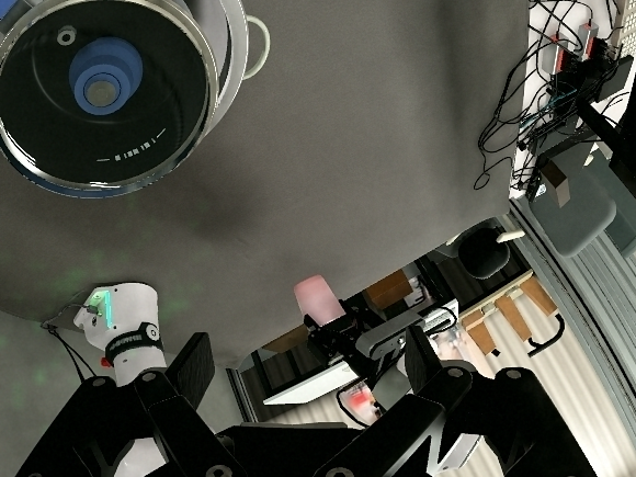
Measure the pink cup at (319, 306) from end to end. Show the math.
Real size ≈ 8.7 cm
Endpoints: (303, 280), (329, 322)
Size in pixels = sqrt((329 - 303)^2 + (322 - 280)^2) = 49 px
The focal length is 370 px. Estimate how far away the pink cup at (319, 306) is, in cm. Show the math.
Distance from the camera = focal length * real size / size in pixels = 370 * 8.7 / 49 = 65.7 cm
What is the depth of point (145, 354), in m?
0.61
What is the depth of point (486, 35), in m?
0.53
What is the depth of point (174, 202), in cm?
57.0
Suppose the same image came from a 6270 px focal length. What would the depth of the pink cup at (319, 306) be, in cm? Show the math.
Distance from the camera = focal length * real size / size in pixels = 6270 * 8.7 / 49 = 1113.2 cm
